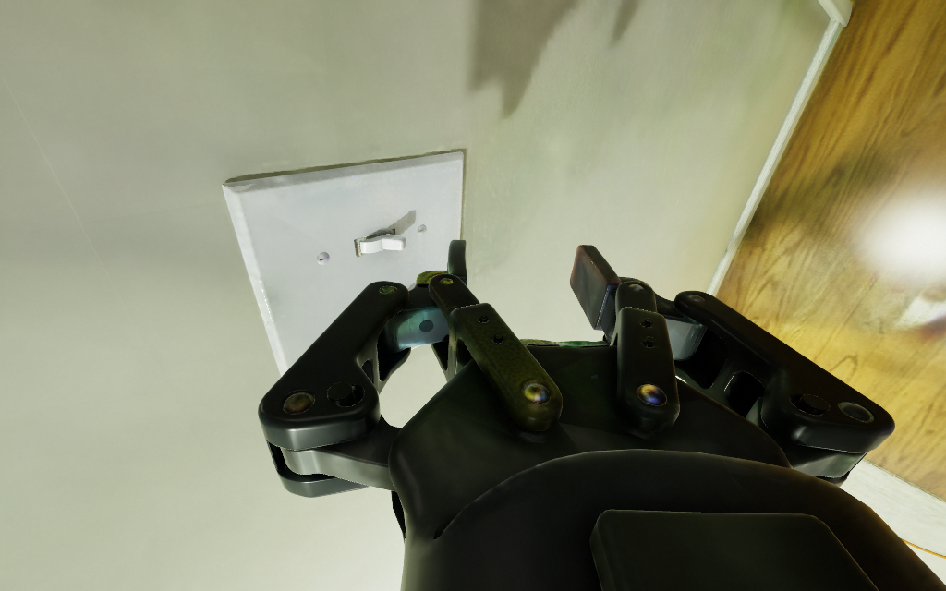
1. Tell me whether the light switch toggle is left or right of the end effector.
left
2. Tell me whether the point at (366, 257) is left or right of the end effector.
left
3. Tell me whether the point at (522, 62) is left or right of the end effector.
right
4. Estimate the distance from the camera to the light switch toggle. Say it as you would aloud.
one hundred ninety-four millimetres
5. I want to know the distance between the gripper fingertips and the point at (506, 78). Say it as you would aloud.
one hundred twenty-two millimetres
